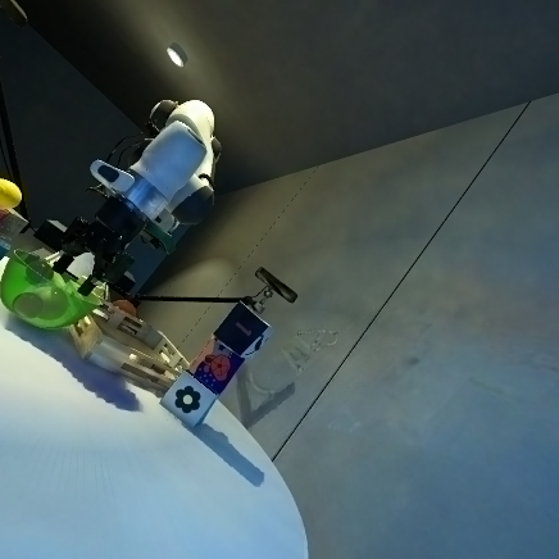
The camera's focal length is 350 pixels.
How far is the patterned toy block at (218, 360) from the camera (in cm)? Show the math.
Physical size ≈ 7.8 cm
Endpoints: (203, 381), (228, 347)
Apparent size = √((228 − 203)² + (381 − 347)²) = 42 px
Depth = focal length × physical size ÷ apparent size = 350 × 7.8 ÷ 42 = 65.0 cm
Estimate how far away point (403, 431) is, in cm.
91.8
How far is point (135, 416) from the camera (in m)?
0.522
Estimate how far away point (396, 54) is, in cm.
152.6
